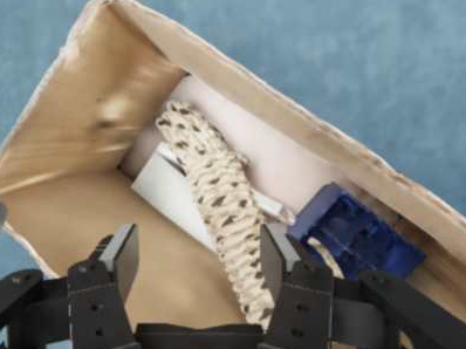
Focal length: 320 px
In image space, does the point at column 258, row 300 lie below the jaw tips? Yep
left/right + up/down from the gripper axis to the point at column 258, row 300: 3.7 cm to the right, 6.0 cm down
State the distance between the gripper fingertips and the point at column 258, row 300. 8.9 cm
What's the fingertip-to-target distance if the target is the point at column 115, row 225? 10.3 cm
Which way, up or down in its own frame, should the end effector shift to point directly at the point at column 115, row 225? Down
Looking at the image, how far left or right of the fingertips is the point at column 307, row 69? 9.4 cm to the right
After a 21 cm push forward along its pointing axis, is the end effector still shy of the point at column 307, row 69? Nope
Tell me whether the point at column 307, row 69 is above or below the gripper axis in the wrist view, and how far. 9.3 cm up
